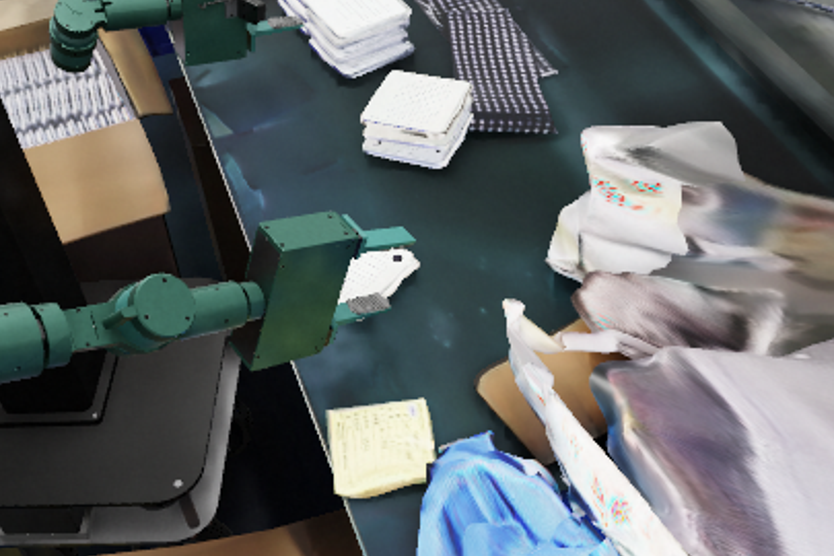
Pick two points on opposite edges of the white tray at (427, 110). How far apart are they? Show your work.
Physical span ~ 12.1 cm
Opposite edges: (375, 96), (462, 113)
Span in the image = sqrt((462 - 375)**2 + (113 - 96)**2) = 89 px
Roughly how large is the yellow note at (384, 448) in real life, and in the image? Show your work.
Physical span ~ 10.6 cm
Opposite edges: (332, 455), (434, 442)
Span in the image = sqrt((434 - 332)**2 + (455 - 442)**2) = 103 px
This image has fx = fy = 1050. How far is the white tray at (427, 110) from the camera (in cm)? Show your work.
Distance from the camera = focal length * physical span / span in the image = 1050 * 12.1 / 89 = 142.8 cm
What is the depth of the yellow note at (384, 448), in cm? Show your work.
Distance from the camera = focal length * physical span / span in the image = 1050 * 10.6 / 103 = 108.1 cm
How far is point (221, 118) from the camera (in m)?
1.483
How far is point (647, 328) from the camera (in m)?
1.093
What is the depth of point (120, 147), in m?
1.735
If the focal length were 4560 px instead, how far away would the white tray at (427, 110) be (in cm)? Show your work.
Distance from the camera = focal length * physical span / span in the image = 4560 * 12.1 / 89 = 620.0 cm
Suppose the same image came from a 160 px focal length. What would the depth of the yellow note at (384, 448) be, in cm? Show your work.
Distance from the camera = focal length * physical span / span in the image = 160 * 10.6 / 103 = 16.5 cm
